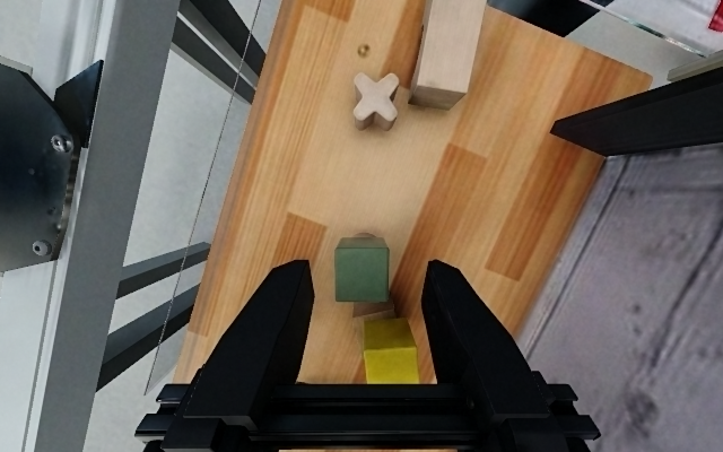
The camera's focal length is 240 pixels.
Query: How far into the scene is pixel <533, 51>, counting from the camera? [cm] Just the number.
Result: 15.1
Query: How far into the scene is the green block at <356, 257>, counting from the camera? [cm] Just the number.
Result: 11.3
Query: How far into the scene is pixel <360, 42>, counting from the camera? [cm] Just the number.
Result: 15.1
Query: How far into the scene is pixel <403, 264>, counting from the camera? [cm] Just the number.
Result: 17.2
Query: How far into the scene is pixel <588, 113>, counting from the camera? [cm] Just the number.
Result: 13.3
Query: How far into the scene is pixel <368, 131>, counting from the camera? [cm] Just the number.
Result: 15.9
